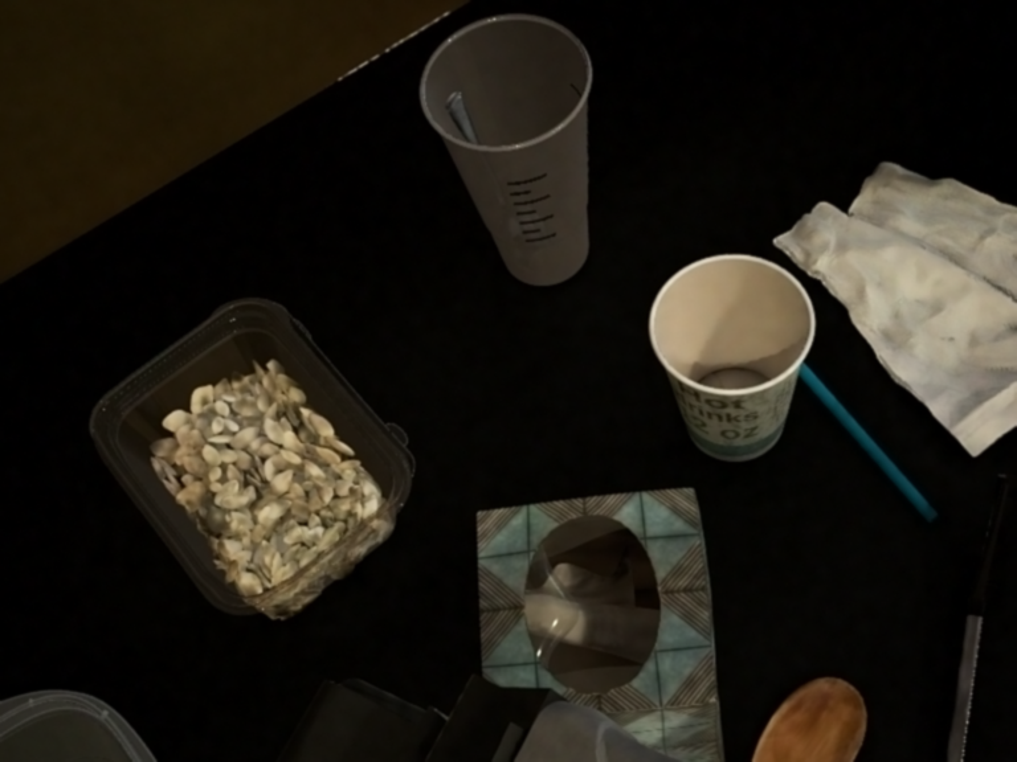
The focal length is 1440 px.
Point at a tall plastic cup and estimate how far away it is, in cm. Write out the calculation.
Pixel: (530, 101)
Opposite edges: (447, 148), (586, 150)
Size in the image = sqrt((586 - 447)^2 + (150 - 148)^2) = 139 px
Actual size ≈ 8.3 cm
Depth = focal length * actual size / size in the image = 1440 * 8.3 / 139 = 86.0 cm
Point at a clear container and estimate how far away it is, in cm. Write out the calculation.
Pixel: (246, 326)
Opposite edges: (173, 343), (344, 567)
Size in the image = sqrt((344 - 173)^2 + (567 - 343)^2) = 282 px
Actual size ≈ 17.9 cm
Depth = focal length * actual size / size in the image = 1440 * 17.9 / 282 = 91.4 cm
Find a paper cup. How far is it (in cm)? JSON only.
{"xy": [736, 352], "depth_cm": 87.8}
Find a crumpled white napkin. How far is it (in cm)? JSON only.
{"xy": [962, 270], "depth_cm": 89.0}
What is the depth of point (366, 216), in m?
1.003
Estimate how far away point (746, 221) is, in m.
0.953
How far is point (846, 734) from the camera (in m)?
0.774
